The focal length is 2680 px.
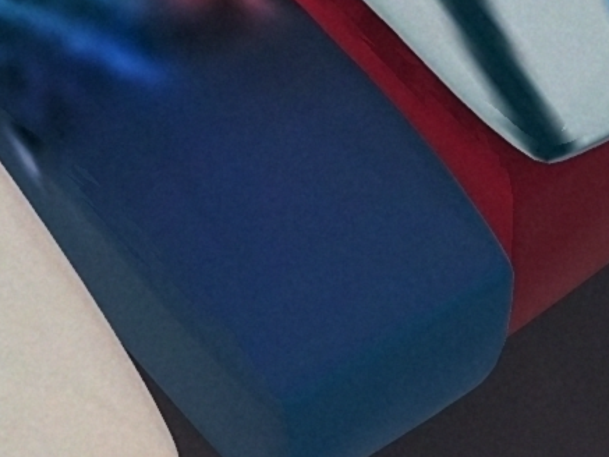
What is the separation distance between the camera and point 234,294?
41.4 centimetres

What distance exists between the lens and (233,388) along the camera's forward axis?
0.420 metres

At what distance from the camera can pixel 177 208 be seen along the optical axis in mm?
422

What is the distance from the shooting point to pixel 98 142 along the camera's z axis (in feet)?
1.409

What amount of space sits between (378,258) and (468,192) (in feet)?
0.069

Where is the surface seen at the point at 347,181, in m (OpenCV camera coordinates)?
(0.007, -0.007, 0.423)

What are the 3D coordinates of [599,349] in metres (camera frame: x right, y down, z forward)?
(0.052, 0.021, 0.478)

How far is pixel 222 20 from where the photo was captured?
43.9 centimetres

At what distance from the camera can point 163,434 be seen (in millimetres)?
390

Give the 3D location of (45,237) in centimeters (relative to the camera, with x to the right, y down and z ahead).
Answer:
(-3.9, 0.1, 40.6)

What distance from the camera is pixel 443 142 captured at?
425 mm

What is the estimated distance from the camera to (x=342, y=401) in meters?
0.420

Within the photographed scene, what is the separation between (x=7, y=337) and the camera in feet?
1.285

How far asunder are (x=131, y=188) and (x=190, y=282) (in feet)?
0.063

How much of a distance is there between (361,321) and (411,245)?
0.048 feet
